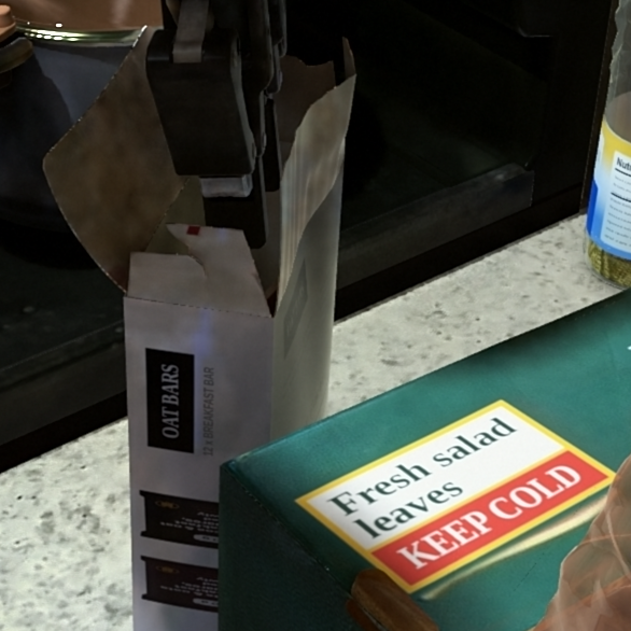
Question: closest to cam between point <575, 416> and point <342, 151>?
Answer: point <575, 416>

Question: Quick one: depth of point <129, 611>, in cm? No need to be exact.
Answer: roughly 83 cm

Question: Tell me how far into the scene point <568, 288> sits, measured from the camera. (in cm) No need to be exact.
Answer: roughly 107 cm

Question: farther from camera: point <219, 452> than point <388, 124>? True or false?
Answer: false

